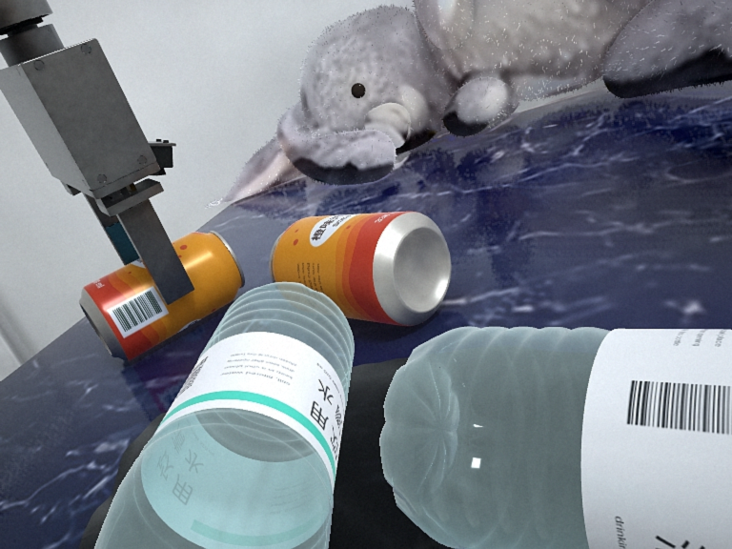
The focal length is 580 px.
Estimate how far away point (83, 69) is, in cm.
33.0
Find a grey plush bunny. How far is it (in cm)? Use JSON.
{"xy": [368, 119], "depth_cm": 72.4}
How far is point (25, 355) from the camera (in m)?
1.340
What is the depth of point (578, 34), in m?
0.630
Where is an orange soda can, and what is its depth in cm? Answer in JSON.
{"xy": [416, 263], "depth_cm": 33.5}
